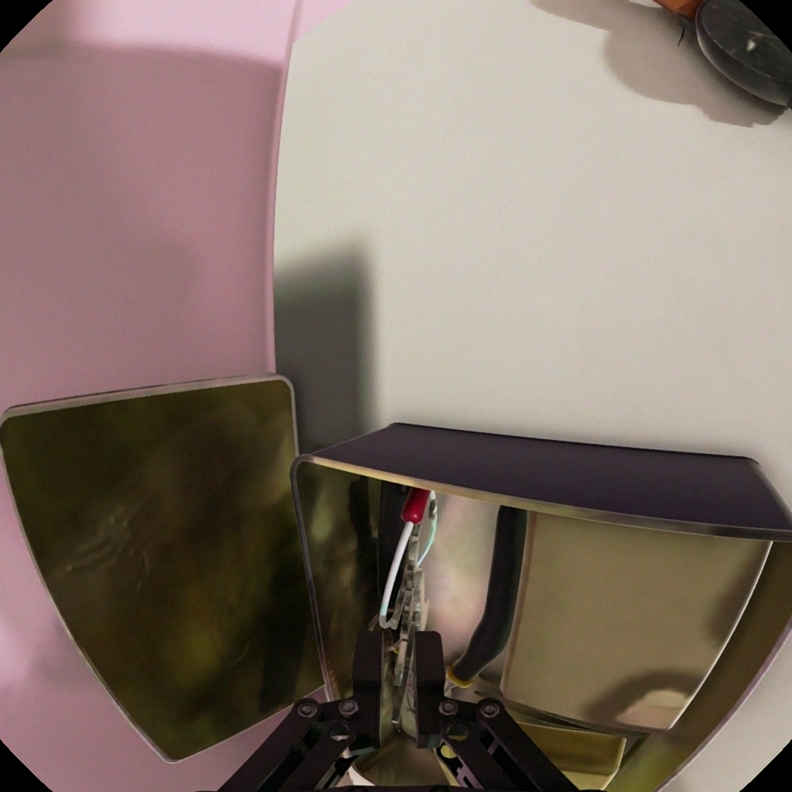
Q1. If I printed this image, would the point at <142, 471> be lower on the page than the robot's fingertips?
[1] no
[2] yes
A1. 1

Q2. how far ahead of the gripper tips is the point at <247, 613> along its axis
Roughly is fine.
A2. 2 inches

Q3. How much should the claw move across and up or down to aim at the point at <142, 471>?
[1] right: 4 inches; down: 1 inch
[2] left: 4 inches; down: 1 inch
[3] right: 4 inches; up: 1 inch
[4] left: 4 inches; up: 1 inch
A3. 4

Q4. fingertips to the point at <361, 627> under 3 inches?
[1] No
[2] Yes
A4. 2

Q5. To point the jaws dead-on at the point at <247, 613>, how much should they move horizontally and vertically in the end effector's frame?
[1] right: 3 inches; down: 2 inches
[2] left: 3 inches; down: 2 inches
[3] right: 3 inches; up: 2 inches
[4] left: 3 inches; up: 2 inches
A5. 2

